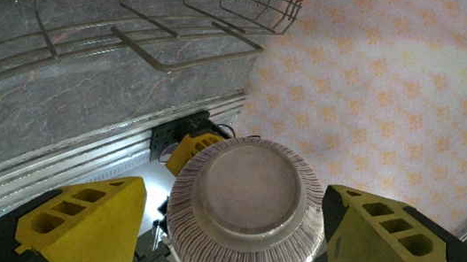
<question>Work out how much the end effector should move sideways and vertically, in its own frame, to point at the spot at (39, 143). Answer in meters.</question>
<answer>Go 0.319 m left and 0.080 m down.</answer>
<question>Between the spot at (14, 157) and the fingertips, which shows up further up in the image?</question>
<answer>The spot at (14, 157) is further up in the image.</answer>
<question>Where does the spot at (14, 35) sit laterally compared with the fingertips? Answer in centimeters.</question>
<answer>Roughly 26.3 cm left for the spot at (14, 35).</answer>
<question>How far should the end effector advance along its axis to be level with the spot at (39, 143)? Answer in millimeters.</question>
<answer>Looks like 131 mm.</answer>
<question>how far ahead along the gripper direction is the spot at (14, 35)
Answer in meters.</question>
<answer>0.106 m.</answer>
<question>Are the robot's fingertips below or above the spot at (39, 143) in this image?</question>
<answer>The robot's fingertips appear below the spot at (39, 143) in the image.</answer>
